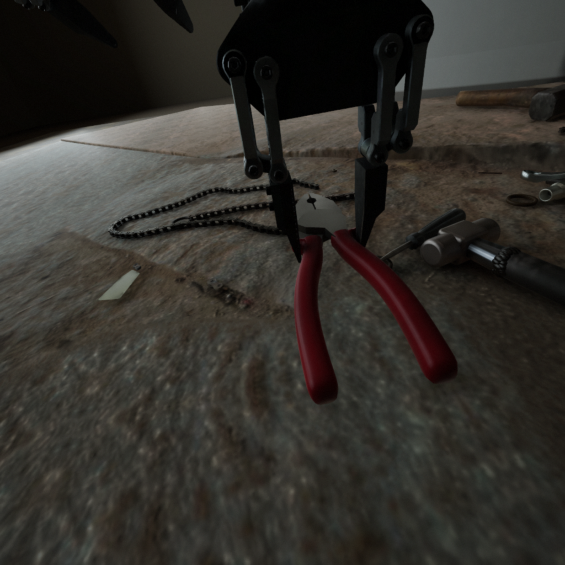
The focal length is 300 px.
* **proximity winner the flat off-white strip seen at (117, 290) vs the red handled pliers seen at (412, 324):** The red handled pliers
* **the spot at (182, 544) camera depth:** 0.154 m
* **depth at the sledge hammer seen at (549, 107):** 0.486 m
